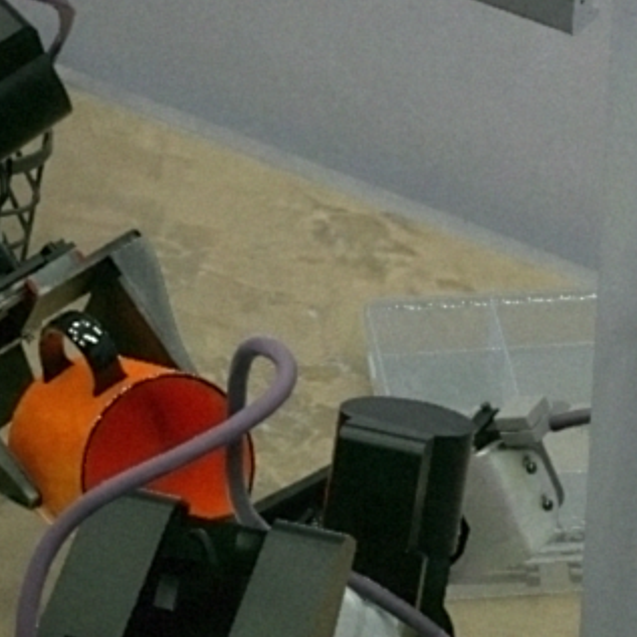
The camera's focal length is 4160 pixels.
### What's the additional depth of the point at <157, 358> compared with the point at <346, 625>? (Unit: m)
0.37

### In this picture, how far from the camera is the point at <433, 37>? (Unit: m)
2.29

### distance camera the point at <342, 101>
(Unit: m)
2.35

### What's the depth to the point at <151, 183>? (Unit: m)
2.35

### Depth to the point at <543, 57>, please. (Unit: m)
2.26

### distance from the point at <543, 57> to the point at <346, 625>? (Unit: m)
0.75

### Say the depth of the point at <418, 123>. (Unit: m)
2.33

